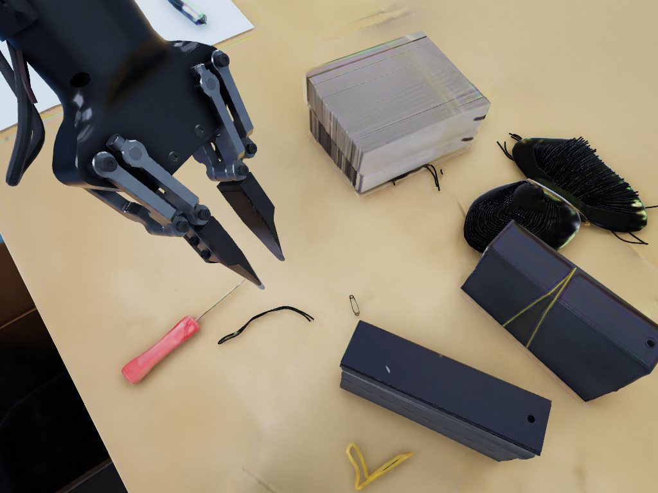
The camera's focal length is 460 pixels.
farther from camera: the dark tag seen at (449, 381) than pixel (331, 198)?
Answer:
Nope
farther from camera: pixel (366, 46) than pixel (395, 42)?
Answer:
Yep
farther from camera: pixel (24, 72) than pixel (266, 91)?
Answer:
Nope
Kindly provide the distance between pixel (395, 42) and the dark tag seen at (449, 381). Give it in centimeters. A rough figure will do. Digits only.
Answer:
32
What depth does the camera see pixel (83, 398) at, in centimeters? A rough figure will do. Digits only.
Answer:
35
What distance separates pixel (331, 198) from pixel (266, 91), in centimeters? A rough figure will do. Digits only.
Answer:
16
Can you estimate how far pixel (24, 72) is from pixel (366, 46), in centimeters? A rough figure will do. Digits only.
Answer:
44
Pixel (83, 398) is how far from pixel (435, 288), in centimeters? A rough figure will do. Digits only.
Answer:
29
